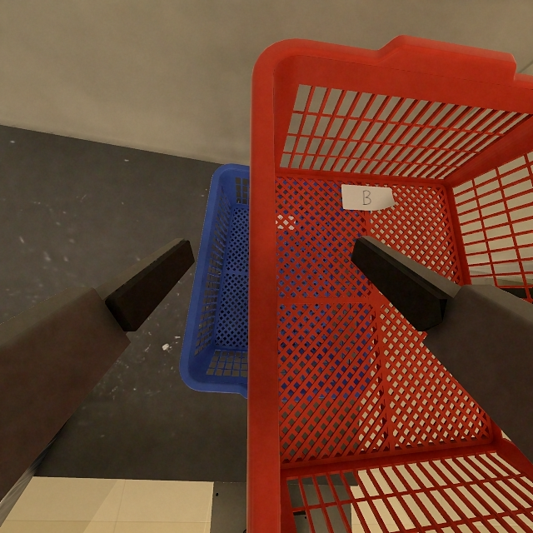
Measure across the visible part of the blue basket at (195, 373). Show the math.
Physical size ≈ 32.1 cm
Edges: (213, 392), (215, 170)
Apparent size = sqrt((215 - 213)^2 + (392 - 170)^2) = 222 px
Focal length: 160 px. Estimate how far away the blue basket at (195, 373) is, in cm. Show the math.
Depth = focal length * physical size / apparent size = 160 * 32.1 / 222 = 23.1 cm
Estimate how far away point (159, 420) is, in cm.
28.3
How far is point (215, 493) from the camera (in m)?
0.561
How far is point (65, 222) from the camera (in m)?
0.318
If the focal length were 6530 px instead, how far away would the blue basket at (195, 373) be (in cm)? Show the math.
Depth = focal length * physical size / apparent size = 6530 * 32.1 / 222 = 944.2 cm
